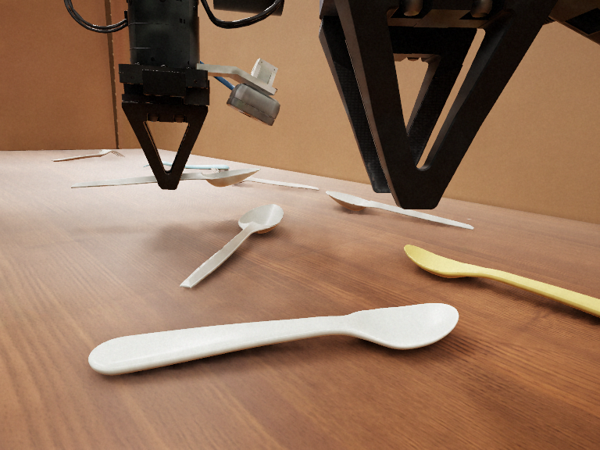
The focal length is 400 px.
| estimated depth of the yellow spoon near (562,296) | 22 centimeters |
| farther from lens, the point at (412,438) or the white spoon near (438,324) | The white spoon near (438,324) |
| the point at (115,145) distance from lens | 110 centimeters |
| foreground pick, the point at (454,212) vs the point at (346,177) | The point at (454,212) |
| extra camera distance the point at (151,123) compared to the point at (309,331) | 99 centimeters |
| depth reading for the point at (188,32) | 32 centimeters |
| 3D dist the yellow spoon near (562,296) to the white spoon near (438,324) | 9 centimeters |
